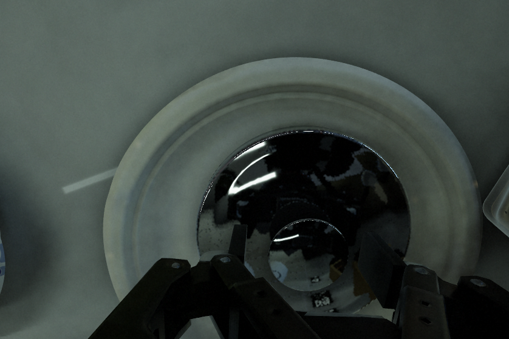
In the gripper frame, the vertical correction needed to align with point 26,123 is 6.2 centimetres up.
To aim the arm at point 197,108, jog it 5.6 centimetres left and 7.1 centimetres up.
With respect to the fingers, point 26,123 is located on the left.
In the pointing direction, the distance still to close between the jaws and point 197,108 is 0.8 centimetres.
